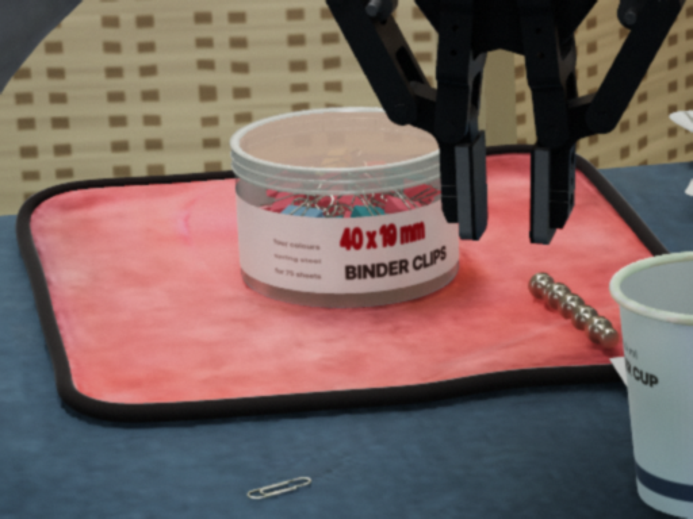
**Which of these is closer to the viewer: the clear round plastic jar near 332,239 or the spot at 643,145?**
clear round plastic jar near 332,239

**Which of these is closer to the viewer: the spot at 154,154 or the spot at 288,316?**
spot at 288,316

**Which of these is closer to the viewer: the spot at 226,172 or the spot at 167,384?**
spot at 167,384

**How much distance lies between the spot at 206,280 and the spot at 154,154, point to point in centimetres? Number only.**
73

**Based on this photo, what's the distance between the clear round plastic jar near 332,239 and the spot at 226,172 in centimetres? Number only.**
21

